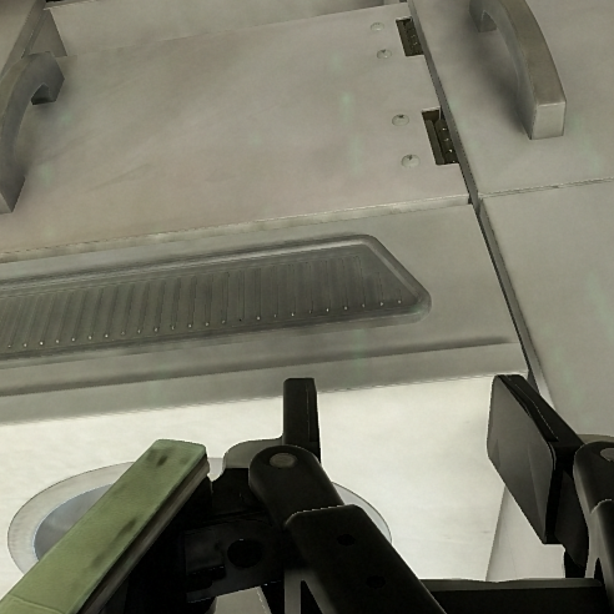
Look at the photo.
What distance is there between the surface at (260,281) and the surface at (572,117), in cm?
15.7

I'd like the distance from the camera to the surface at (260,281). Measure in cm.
26.1

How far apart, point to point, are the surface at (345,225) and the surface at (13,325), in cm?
13.4

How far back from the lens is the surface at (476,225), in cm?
27.3

